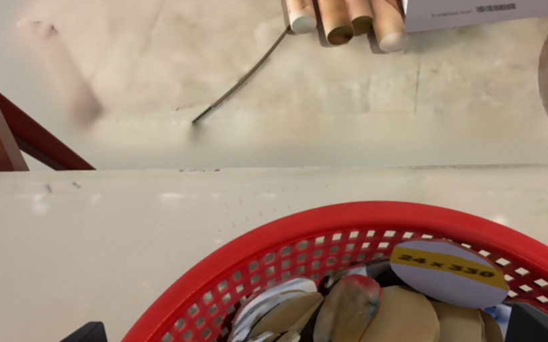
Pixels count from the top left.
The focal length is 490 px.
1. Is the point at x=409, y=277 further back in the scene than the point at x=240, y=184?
no
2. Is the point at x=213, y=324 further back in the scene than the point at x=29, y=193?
no
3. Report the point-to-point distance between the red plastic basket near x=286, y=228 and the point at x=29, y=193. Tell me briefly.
Roughly 10.4 inches in a straight line.
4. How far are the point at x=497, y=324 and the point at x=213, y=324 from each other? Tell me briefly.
Somewhere around 5.8 inches.
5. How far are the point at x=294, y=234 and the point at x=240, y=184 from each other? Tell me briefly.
Straight line: 5.4 inches.
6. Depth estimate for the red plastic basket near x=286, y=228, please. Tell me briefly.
About 9.9 inches from the camera.
